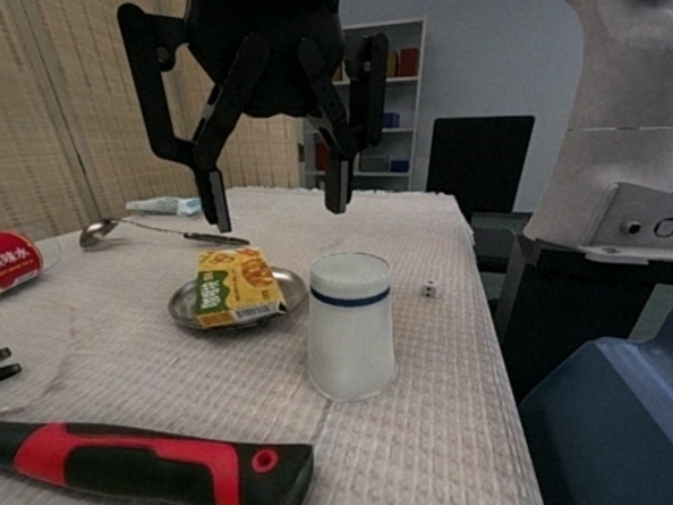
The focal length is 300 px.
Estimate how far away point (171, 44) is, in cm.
14.1
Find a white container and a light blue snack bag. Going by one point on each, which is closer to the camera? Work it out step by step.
White container: at (357, 306), depth ~ 18.5 cm
Light blue snack bag: at (148, 209), depth ~ 68.3 cm
Compare the depths: 18.5 < 68.3
Closer to the camera: white container
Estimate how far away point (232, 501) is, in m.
0.133
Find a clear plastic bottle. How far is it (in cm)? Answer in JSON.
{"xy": [2, 264], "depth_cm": 34.3}
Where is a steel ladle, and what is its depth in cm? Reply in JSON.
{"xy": [96, 234], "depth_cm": 52.2}
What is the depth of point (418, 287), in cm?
35.0
